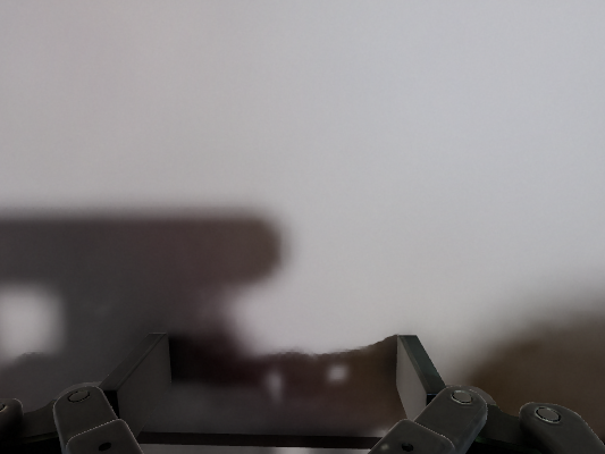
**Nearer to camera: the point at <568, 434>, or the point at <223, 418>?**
The point at <568, 434>.

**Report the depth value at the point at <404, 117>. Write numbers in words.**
One hundred thirty millimetres.

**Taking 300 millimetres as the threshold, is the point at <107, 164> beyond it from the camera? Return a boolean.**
False

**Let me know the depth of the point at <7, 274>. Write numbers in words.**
One hundred forty-seven millimetres.

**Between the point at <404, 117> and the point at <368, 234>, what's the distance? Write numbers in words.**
Forty-one millimetres.

